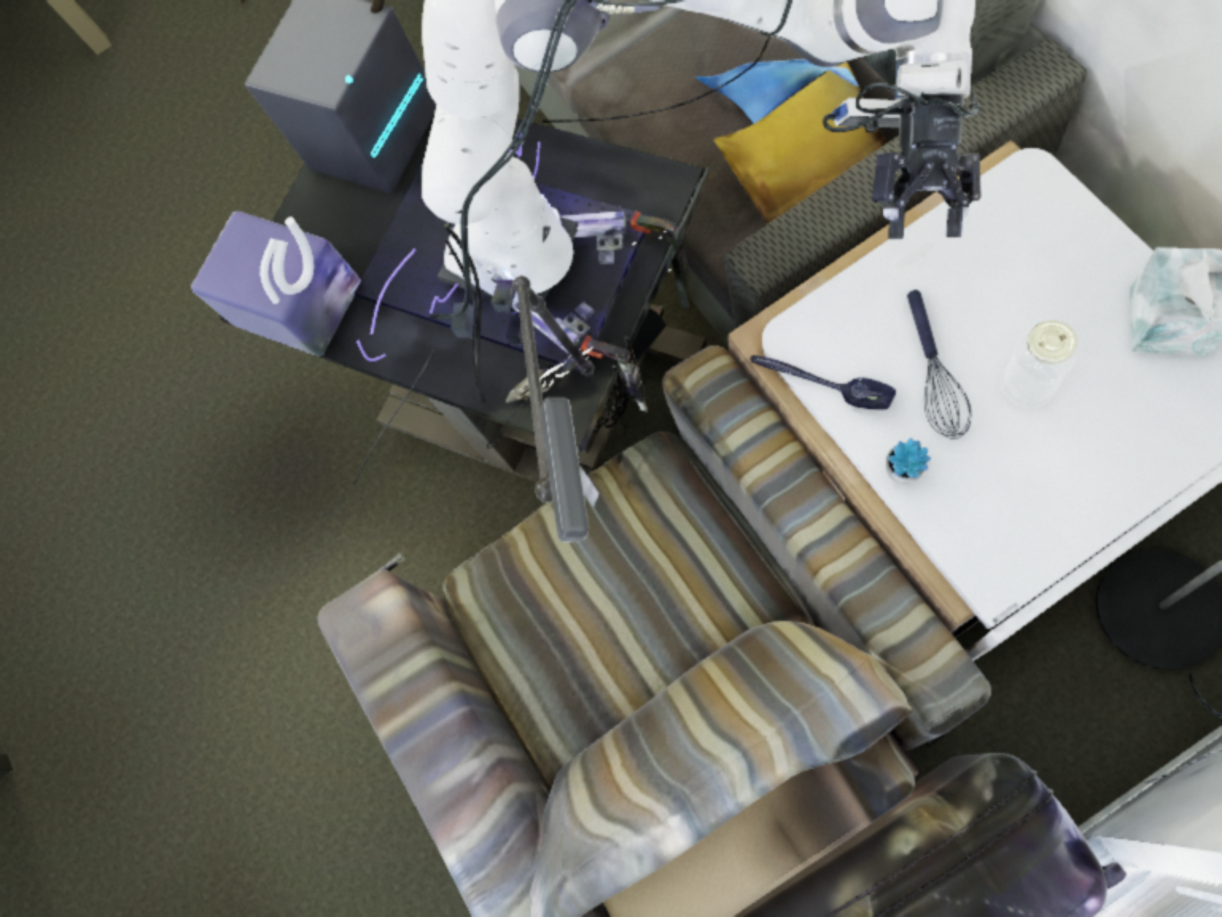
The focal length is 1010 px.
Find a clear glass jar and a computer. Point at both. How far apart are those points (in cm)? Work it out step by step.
Clear glass jar: pixel (1039, 386), depth: about 151.1 cm
Computer: pixel (346, 115), depth: about 167.1 cm
Offset across the image: about 116.8 cm
Depth offset = 167.1 - 151.1 = 16.0 cm
Straight-line distance = sqrt(offset across the image^2 + depth offset^2) = sqrt(116.8^2 + 16.0^2) = 117.9 cm
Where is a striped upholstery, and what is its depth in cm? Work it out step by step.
Location: (786, 682)
Edge pixels: (542, 844), (868, 654)
Span in pixels = sqrt((868 - 542)^2 + (844 - 654)^2) = 377 px
Physical span: about 58.0 cm
Depth = focal length * physical span / span in pixels = 1010 * 58.0 / 377 = 155.4 cm
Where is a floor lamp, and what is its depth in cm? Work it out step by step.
Location: (1165, 608)
Edge pixels: (1159, 549), (1159, 668)
Span in pixels = 668 - 549 = 119 px
Physical span: about 24.7 cm
Depth = focal length * physical span / span in pixels = 1010 * 24.7 / 119 = 209.6 cm
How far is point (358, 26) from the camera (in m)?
1.689
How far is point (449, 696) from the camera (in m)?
1.690
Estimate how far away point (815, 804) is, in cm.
157.2
